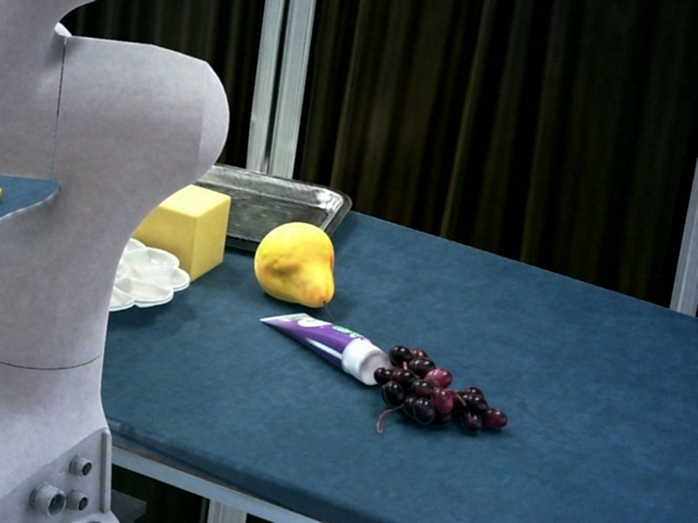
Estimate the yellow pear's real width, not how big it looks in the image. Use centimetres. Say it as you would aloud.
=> seven centimetres
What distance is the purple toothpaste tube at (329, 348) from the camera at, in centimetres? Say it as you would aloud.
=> two hundred eighty-two centimetres
